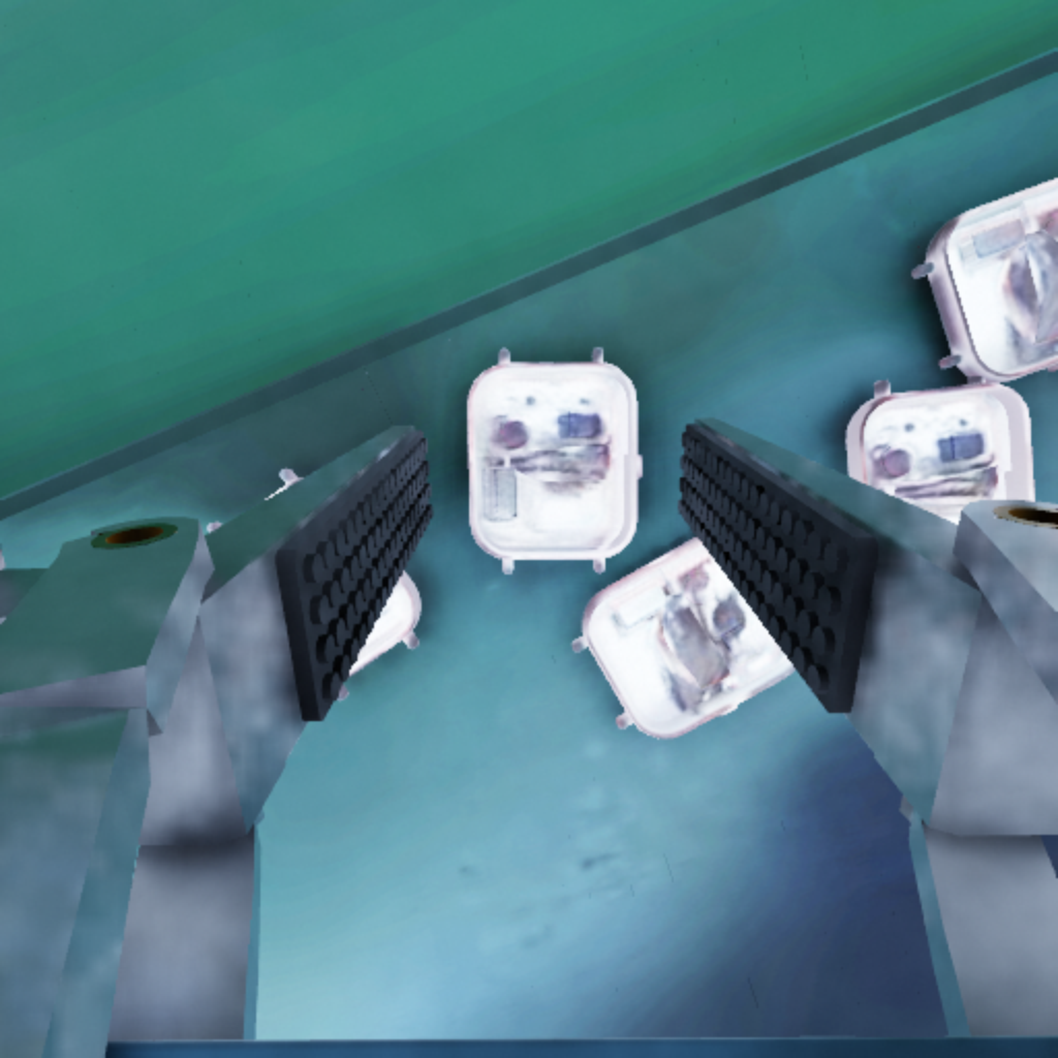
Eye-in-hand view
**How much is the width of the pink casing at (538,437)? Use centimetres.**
4.1

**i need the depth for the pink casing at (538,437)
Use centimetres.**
14.6

